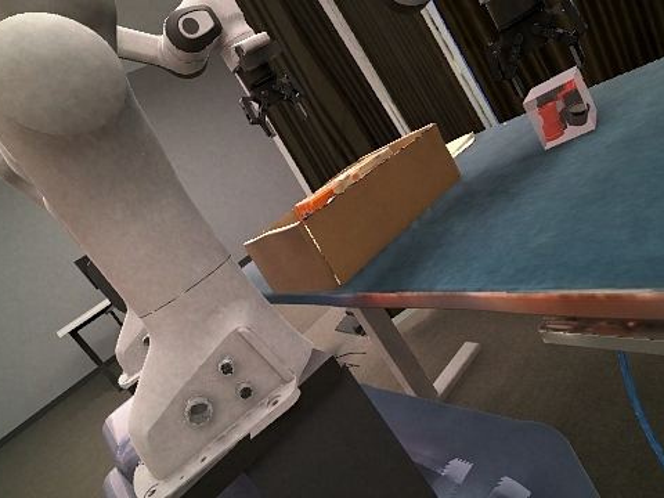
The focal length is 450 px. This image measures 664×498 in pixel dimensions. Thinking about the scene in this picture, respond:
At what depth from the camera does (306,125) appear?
1769mm

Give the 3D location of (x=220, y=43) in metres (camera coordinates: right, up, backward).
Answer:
(-0.235, 0.436, -0.966)

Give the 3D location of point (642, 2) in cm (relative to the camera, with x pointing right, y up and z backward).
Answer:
(74.7, 59.5, -103.8)

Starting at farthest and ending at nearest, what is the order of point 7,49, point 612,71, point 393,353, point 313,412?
point 393,353 > point 612,71 > point 313,412 > point 7,49

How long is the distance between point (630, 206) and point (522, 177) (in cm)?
26.0

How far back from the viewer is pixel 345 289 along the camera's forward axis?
68.3 cm

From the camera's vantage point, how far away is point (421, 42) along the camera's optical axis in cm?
132.9

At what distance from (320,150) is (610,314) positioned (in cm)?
154.7

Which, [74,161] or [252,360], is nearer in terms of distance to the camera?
[74,161]

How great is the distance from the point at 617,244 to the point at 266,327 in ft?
1.097

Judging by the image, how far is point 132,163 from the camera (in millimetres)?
394

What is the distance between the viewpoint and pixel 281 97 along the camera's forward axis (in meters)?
1.025

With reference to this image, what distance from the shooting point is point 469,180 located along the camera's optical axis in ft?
2.691

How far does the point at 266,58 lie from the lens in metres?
0.943

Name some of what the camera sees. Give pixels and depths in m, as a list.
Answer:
- cardboard box (390, 188): 0.768 m
- translucent box (574, 111): 0.667 m

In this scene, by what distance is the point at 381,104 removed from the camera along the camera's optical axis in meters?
1.756

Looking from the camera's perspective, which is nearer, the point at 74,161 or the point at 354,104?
the point at 74,161

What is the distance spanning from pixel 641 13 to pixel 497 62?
0.630 meters
